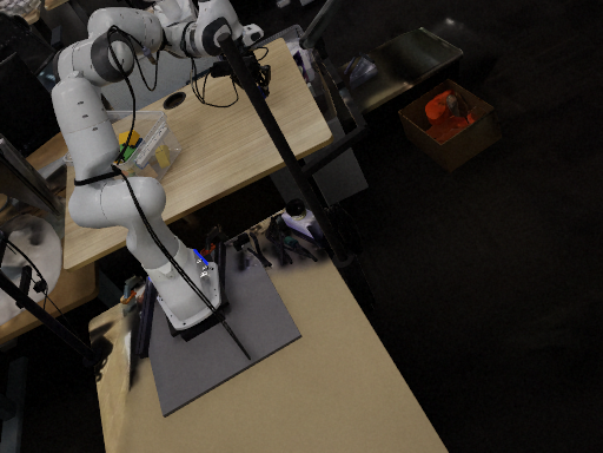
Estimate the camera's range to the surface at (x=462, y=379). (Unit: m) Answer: 2.20 m
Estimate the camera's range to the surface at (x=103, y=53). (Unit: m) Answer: 1.40 m
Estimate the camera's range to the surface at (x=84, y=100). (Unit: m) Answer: 1.41 m
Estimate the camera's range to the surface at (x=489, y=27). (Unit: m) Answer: 3.42 m
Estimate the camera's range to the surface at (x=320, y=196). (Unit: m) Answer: 2.39 m
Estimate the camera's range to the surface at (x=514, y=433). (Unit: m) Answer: 2.02 m
